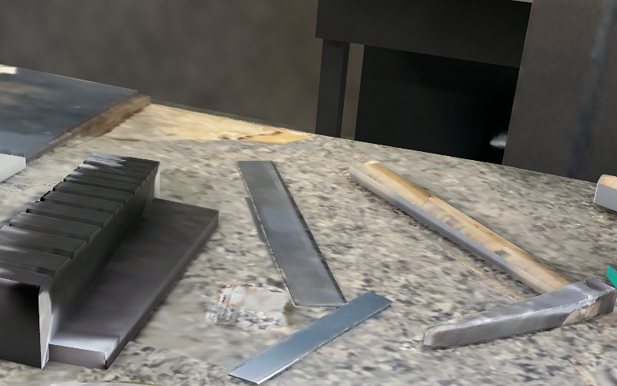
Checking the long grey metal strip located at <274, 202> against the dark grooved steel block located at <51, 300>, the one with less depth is the dark grooved steel block.
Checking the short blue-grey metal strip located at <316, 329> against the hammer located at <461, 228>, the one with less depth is the short blue-grey metal strip.
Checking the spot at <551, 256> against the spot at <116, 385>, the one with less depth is the spot at <116, 385>.
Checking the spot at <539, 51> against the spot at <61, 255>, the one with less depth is the spot at <61, 255>.
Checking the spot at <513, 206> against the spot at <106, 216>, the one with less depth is the spot at <106, 216>.
